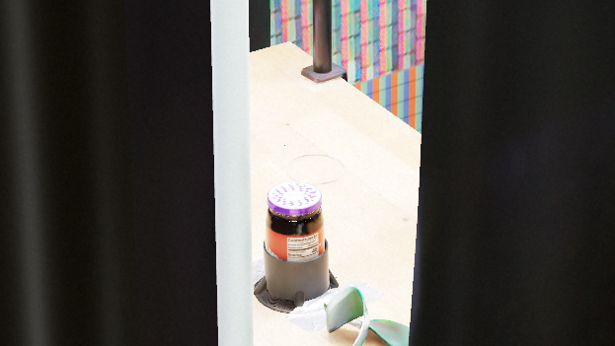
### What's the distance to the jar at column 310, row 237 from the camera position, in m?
2.49

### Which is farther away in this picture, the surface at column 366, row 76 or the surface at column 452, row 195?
surface at column 366, row 76

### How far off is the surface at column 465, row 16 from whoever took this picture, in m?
1.53

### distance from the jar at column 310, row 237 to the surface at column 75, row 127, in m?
1.00

